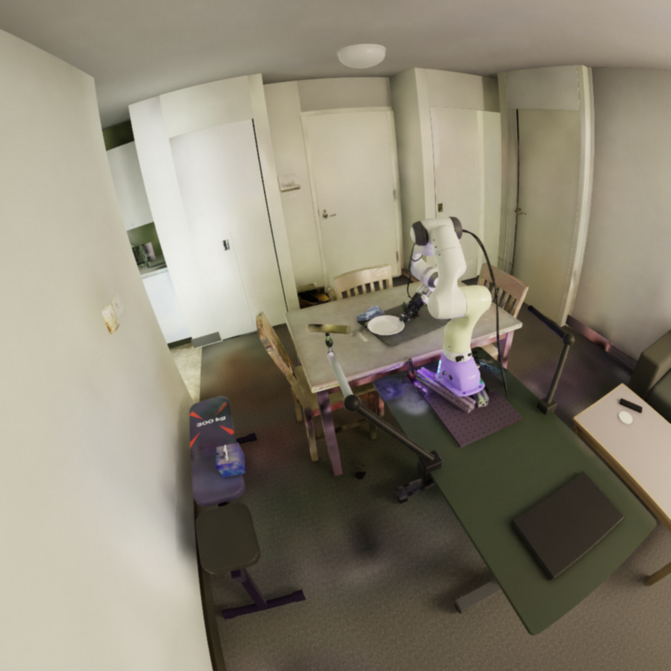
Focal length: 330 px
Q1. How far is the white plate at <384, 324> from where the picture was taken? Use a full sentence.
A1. In this image, the depth of the white plate at <384, 324> is roughly 180 centimeters.

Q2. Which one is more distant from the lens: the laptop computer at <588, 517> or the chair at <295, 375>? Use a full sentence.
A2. In this photo, of the laptop computer at <588, 517> and the chair at <295, 375>, the more distant one is the chair.

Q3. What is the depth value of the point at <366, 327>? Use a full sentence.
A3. The camera sees the point at <366, 327> at a depth of 181 centimeters.

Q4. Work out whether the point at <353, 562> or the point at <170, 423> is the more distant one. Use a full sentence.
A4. Between the point at <353, 562> and the point at <170, 423>, the one lying at greater depth is the point at <170, 423>.

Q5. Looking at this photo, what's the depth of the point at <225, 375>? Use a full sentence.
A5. The depth at the point at <225, 375> is 286 centimeters.

